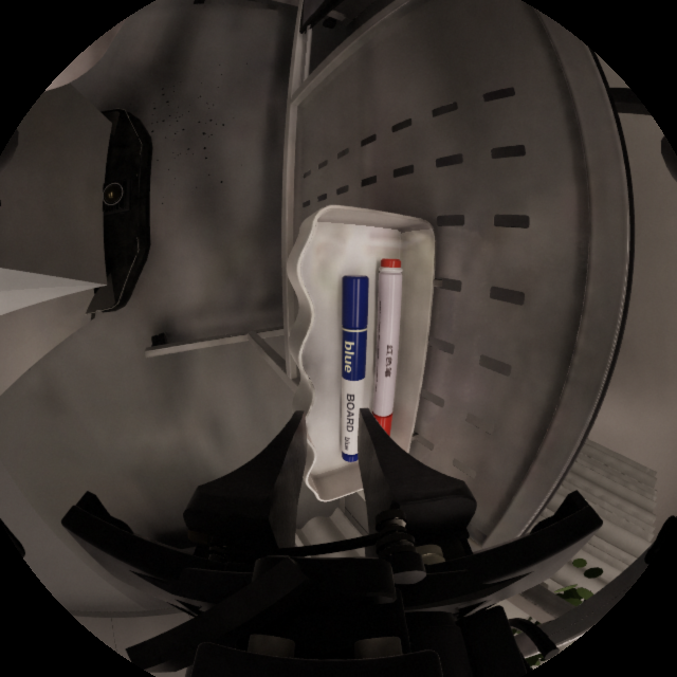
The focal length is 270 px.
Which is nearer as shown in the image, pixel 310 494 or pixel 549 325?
pixel 549 325

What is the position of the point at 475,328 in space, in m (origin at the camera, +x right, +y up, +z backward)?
(0.079, 0.006, -0.140)

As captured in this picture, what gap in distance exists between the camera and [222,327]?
68.1 centimetres

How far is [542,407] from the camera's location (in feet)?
0.350

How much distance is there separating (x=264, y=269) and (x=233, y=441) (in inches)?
21.99

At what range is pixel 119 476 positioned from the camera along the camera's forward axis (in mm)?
576

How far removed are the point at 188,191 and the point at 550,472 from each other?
0.791m

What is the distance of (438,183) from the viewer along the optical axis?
0.139m

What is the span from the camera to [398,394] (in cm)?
20.0

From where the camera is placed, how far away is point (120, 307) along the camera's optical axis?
1.630 ft

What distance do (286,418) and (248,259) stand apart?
532 mm

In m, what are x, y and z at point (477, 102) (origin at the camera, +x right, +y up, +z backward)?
(0.081, 0.138, -0.095)

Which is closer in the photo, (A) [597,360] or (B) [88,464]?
(A) [597,360]

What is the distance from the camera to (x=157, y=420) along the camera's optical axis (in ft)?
2.065

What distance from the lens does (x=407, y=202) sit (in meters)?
0.164

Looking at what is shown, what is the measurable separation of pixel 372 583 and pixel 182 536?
4.119ft

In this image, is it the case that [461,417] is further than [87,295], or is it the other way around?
[87,295]
